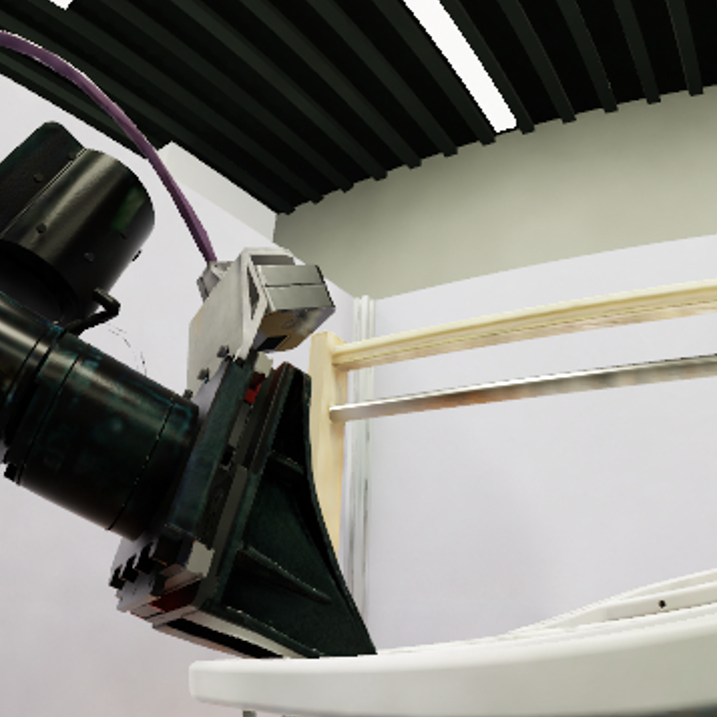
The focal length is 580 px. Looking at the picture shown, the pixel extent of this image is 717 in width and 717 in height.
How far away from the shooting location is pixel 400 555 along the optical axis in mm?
826

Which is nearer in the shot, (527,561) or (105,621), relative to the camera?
(105,621)

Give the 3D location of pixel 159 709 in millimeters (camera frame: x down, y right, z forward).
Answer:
(372, -224, 518)

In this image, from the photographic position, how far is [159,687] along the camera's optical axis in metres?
0.528

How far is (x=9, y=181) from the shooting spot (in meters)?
0.182

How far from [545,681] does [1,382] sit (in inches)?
6.65

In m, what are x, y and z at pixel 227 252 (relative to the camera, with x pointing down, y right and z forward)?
(-0.147, -0.177, 0.768)

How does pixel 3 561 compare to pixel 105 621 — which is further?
pixel 105 621

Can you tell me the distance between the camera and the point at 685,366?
219 millimetres

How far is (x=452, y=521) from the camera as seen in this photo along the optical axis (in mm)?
799

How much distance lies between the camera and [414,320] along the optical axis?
95.6cm

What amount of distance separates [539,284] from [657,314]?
2.076ft

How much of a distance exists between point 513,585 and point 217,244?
1.995ft

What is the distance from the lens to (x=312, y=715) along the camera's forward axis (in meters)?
0.098

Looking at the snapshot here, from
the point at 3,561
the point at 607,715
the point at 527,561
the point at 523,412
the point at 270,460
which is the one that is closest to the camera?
the point at 607,715

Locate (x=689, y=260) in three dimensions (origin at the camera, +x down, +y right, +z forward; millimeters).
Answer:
(-155, 465, 724)

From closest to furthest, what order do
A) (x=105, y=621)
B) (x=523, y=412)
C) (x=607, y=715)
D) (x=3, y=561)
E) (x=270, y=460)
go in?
(x=607, y=715), (x=270, y=460), (x=3, y=561), (x=105, y=621), (x=523, y=412)

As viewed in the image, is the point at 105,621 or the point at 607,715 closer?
the point at 607,715

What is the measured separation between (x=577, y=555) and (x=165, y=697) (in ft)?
1.767

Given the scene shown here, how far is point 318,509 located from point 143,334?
485 millimetres

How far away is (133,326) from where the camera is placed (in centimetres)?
61.7

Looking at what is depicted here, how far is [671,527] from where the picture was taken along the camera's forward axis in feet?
2.053

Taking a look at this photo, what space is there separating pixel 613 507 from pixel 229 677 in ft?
2.192
